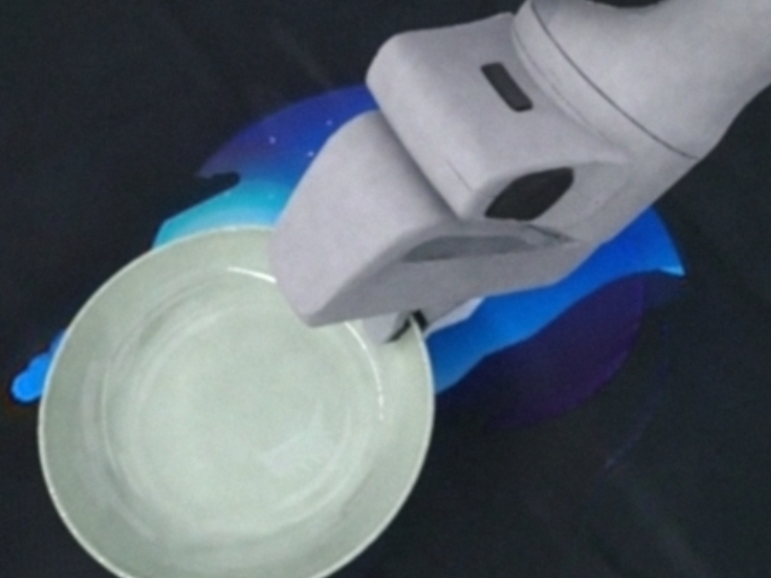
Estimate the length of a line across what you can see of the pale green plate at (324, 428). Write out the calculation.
Real size ≈ 19.8 cm
Edge pixels: (72, 323), (390, 522)
Size in the image = √((390 - 72)² + (522 - 323)²) = 375 px
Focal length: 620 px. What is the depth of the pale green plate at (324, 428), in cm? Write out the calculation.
Distance = focal length × real size / size in the image = 620 × 19.8 / 375 = 32.7 cm
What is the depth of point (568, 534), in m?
0.361
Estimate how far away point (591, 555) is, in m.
0.358
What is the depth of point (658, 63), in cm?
19.1
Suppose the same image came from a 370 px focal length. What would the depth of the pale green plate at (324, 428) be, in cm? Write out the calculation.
Distance = focal length × real size / size in the image = 370 × 19.8 / 375 = 19.5 cm
